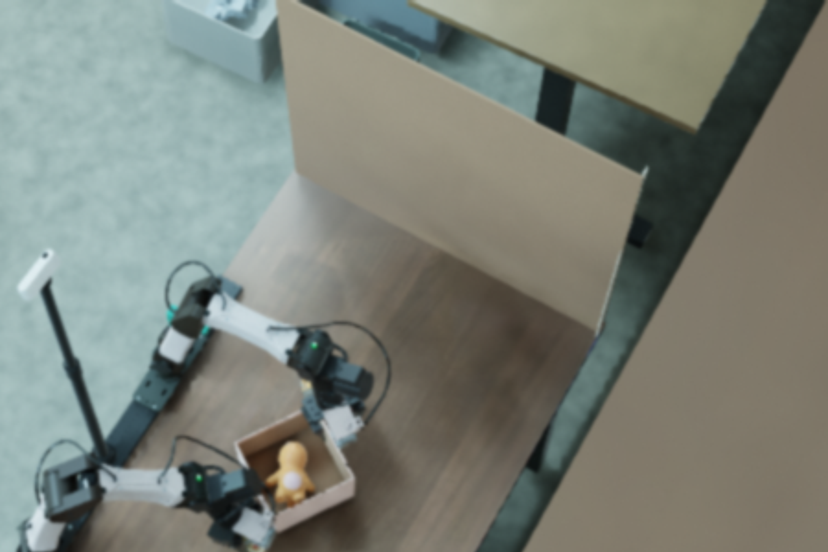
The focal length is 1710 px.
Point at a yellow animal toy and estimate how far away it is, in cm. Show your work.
Location: (287, 486)
Edge pixels: (282, 502), (305, 452)
Size in the image = sqrt((305 - 282)^2 + (502 - 452)^2) = 55 px
Real size: about 11.8 cm
Depth = focal length * real size / size in the image = 1710 * 11.8 / 55 = 366.9 cm
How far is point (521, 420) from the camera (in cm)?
362.5
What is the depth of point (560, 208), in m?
3.318
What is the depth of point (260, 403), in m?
3.635
